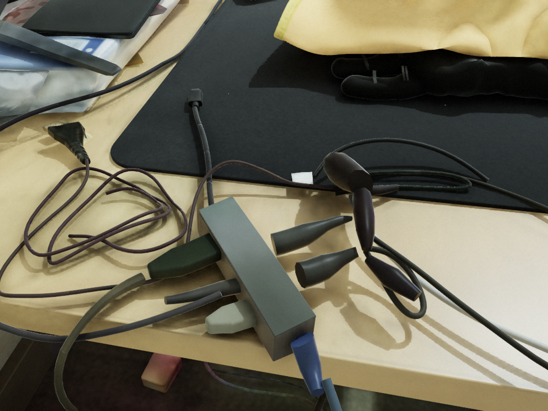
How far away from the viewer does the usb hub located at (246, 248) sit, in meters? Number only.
0.317
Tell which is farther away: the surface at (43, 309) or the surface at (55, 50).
surface at (55, 50)
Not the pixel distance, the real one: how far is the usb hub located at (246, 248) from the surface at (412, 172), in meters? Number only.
0.146
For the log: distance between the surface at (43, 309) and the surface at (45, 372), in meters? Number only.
0.936
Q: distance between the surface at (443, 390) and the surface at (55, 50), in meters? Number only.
0.402
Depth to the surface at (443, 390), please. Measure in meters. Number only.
0.286
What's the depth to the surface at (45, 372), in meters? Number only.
1.133
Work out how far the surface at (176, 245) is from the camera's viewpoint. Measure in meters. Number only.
0.355
